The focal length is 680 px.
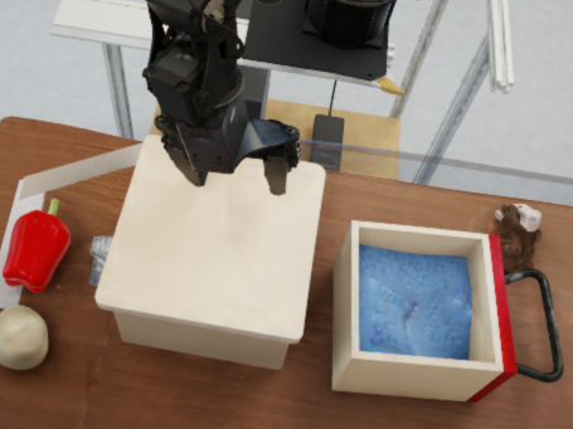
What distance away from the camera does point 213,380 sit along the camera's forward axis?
1.845 feet

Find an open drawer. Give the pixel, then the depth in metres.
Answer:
(485, 267), 0.544 metres

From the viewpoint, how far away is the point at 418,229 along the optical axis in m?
0.55

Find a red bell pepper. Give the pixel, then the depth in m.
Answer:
(33, 234), 0.561 m

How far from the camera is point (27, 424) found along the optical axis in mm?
530

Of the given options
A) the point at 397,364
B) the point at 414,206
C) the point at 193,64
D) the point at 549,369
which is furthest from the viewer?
the point at 414,206

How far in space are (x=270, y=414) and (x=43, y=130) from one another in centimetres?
35.2

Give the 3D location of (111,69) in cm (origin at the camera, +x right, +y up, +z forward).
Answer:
(-24.5, 20.3, 94.6)

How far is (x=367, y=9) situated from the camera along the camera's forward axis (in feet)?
2.19

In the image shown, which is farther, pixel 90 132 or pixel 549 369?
pixel 90 132

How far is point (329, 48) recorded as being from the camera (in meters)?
0.72

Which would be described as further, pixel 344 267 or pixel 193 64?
pixel 344 267

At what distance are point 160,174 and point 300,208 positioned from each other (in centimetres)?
11.3

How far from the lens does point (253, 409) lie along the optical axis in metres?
0.55

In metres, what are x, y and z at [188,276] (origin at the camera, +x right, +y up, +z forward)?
(-0.072, -0.045, 0.496)

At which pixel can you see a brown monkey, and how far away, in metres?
(519, 214), 0.633 metres

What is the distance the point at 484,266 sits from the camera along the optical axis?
546 mm

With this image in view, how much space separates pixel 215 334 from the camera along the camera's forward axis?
518mm

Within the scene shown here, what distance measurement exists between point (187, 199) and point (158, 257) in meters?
0.05

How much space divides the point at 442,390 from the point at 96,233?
1.081ft
